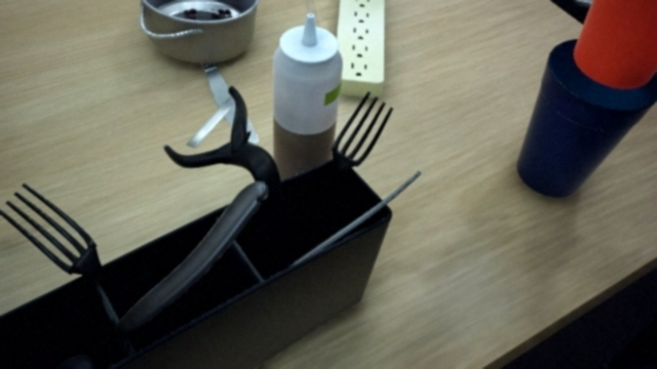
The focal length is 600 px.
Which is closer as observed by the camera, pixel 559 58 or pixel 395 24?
pixel 559 58

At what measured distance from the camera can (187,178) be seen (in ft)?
1.67

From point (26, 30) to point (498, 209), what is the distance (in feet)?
1.66

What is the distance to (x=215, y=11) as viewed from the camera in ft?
2.17

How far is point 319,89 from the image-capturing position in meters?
0.40

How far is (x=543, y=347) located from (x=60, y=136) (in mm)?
1064

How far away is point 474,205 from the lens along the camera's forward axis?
1.695ft

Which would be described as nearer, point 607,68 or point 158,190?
point 607,68

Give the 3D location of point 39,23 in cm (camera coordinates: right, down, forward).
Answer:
(-30.4, -17.0, 62.9)

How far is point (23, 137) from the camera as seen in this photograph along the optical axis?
52.5cm

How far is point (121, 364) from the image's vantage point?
0.29m

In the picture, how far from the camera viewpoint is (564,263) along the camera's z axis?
1.591 feet

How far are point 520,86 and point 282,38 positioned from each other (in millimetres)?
324

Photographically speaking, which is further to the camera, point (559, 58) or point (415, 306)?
point (559, 58)

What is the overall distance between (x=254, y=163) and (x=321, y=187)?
6.3 centimetres

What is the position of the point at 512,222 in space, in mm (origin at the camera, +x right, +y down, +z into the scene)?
(156, 33, 508)

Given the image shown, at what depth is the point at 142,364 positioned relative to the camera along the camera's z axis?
0.984 ft
